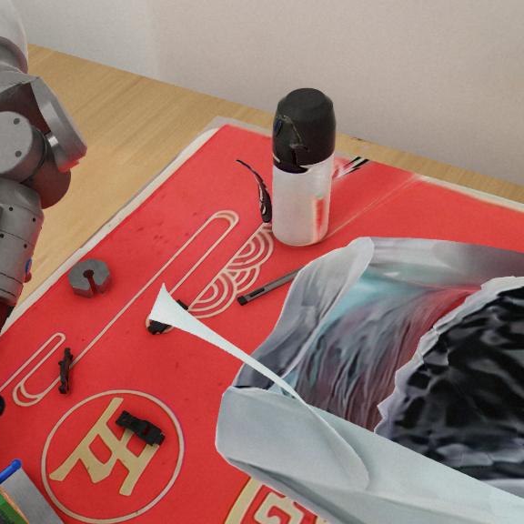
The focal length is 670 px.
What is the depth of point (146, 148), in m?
2.34
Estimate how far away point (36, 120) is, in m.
0.60
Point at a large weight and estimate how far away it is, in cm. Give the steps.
Pixel: (92, 271)
Opposite edges: (71, 285), (109, 271)
Span in the image = sqrt((109 - 71)^2 + (285 - 271)^2) = 40 px
Actual span ≈ 4.9 cm
Depth = focal length * actual span / span in the image = 670 * 4.9 / 40 = 82.1 cm
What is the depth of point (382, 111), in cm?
210.6
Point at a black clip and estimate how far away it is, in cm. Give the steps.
Pixel: (64, 382)
Opposite edges: (61, 393), (67, 347)
Span in the image = sqrt((67 - 61)^2 + (393 - 347)^2) = 46 px
Actual span ≈ 5.4 cm
Depth = focal length * actual span / span in the image = 670 * 5.4 / 46 = 78.7 cm
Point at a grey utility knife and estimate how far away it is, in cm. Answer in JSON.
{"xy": [261, 289], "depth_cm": 78.6}
